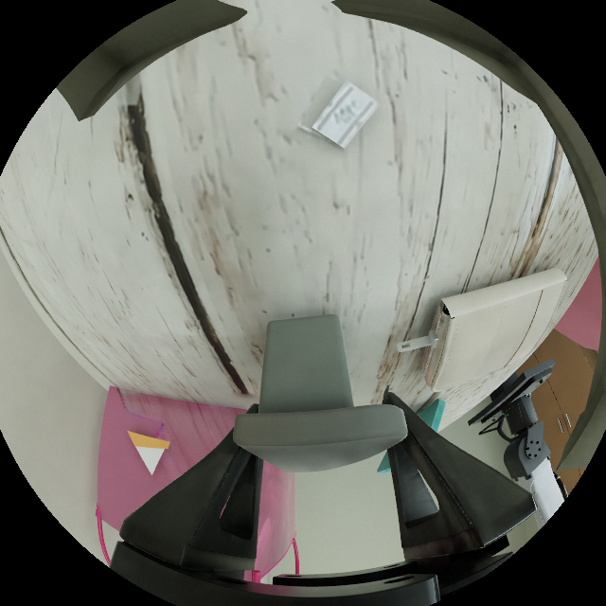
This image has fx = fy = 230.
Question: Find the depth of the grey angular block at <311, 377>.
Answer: Roughly 8.2 cm

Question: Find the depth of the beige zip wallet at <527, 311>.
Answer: Roughly 9.1 cm

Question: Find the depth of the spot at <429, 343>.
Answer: Roughly 11.7 cm

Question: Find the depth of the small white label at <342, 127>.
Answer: Roughly 5.8 cm

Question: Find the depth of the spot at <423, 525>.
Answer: Roughly 3.8 cm

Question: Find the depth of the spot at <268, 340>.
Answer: Roughly 9.8 cm

